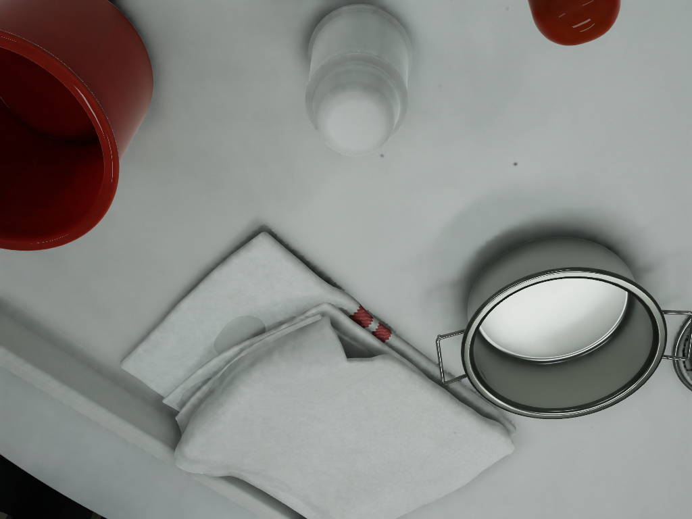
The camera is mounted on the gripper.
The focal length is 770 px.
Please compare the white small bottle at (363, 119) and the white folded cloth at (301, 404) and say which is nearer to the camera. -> Closer: the white small bottle
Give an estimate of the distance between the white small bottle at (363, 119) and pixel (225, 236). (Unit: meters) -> The distance is about 0.142 m.
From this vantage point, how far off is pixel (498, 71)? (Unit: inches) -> Pixel (498, 71) sits about 13.4 in away.
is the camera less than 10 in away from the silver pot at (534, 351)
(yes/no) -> no
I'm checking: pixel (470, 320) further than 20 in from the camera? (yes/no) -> no
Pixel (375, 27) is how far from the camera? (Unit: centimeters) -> The camera is 31.1 cm from pixel (375, 27).
